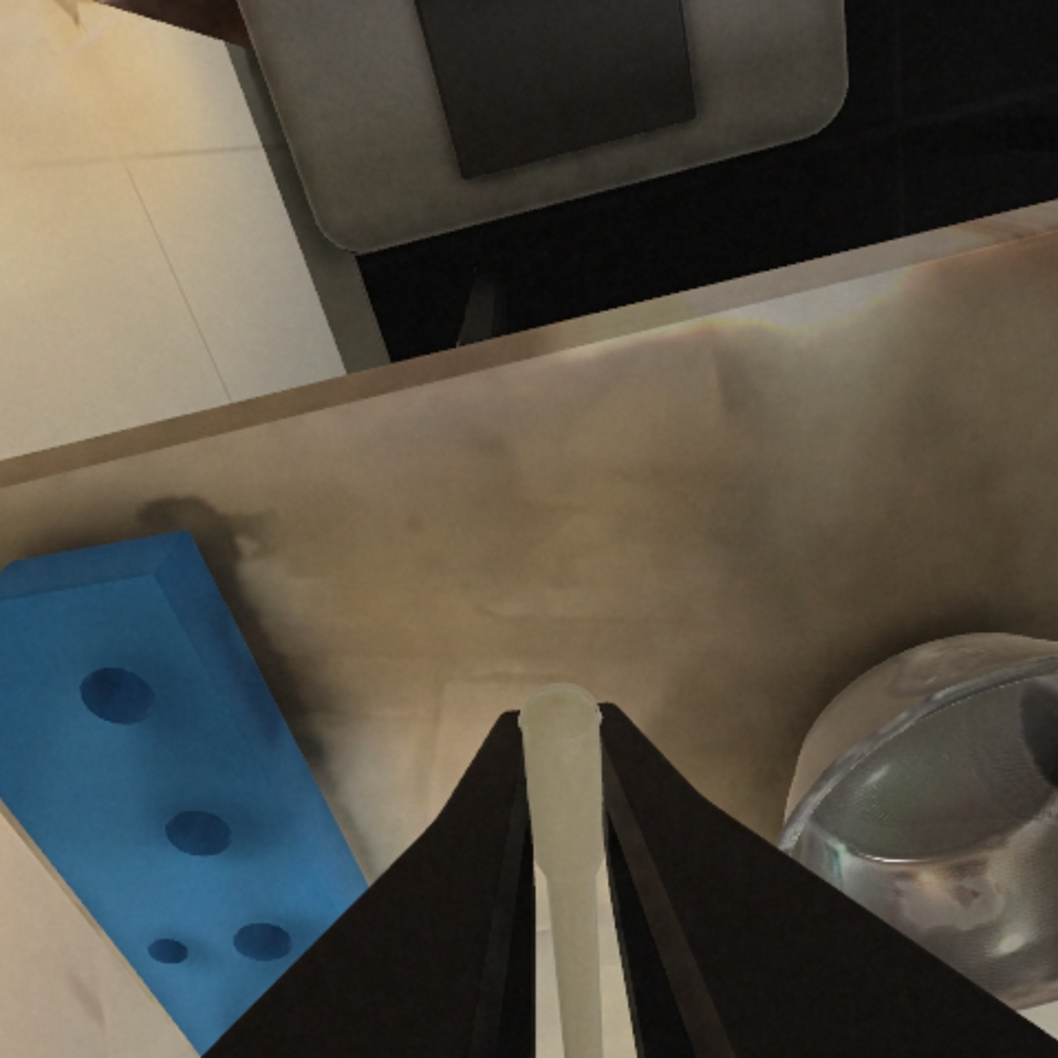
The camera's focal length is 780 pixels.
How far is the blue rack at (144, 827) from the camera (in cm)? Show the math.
Actual span ≈ 5.2 cm
Opposite edges: (46, 854), (266, 684)
Apparent span = √((266 − 46)² + (854 − 684)²) = 278 px
Distance = focal length × actual span ÷ apparent span = 780 × 5.2 ÷ 278 = 14.6 cm
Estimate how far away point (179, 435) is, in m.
0.129
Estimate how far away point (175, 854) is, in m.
0.147
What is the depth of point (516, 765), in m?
0.089
